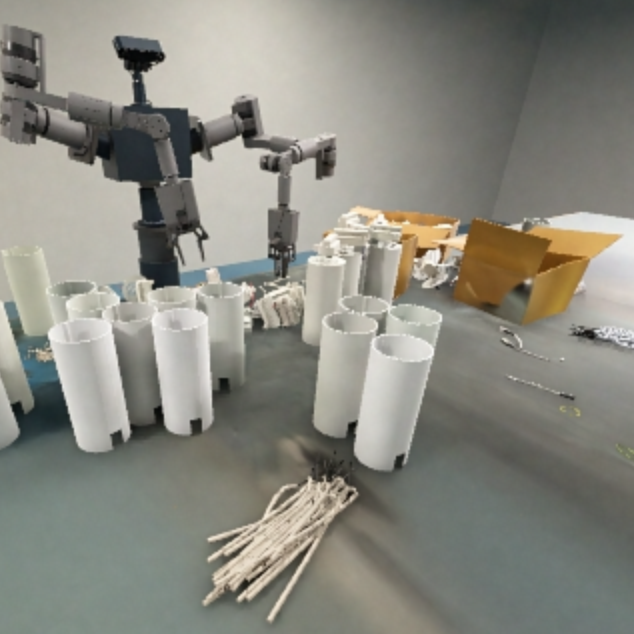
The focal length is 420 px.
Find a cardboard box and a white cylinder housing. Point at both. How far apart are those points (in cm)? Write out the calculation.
Cardboard box: at (545, 275), depth ≈ 112.4 cm
White cylinder housing: at (101, 415), depth ≈ 63.9 cm
Difference in the image plane ≈ 104.1 cm
Depth difference = 112.4 − 63.9 = 48.5 cm
Straight-line distance = √(difference in the image plane² + depth difference²) = √(104.1² + 48.5²) = 114.8 cm
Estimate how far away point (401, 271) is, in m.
1.286
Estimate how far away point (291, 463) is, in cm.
66.2
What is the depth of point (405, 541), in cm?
54.2
